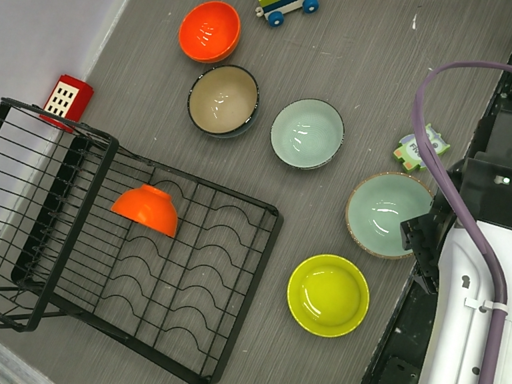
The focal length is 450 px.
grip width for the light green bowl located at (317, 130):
11.3 centimetres
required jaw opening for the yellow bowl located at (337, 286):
11.3 centimetres
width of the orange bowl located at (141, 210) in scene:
9.3 centimetres
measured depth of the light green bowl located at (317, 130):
73.6 centimetres
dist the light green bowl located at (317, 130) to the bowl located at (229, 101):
16.7 centimetres
